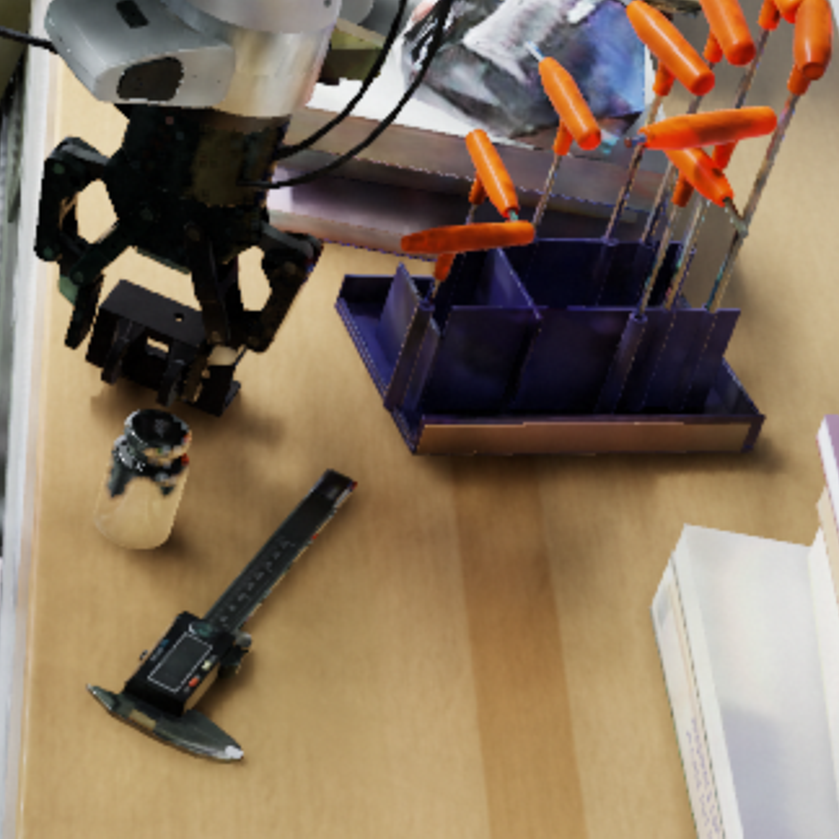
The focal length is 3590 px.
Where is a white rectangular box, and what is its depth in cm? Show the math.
Location: (749, 633)
Opposite edges: (696, 688), (820, 674)
Size in pixels = sqrt((820 - 696)^2 + (688 - 674)^2) = 125 px
True size ≈ 5.8 cm
Depth = focal length * true size / size in pixels = 3590 * 5.8 / 125 = 166.6 cm
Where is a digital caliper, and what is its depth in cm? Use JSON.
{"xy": [138, 705], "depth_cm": 161.0}
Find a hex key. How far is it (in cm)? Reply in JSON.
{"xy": [731, 32], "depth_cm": 181.1}
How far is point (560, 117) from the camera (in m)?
1.846
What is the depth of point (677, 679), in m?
1.697
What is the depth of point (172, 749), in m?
1.598
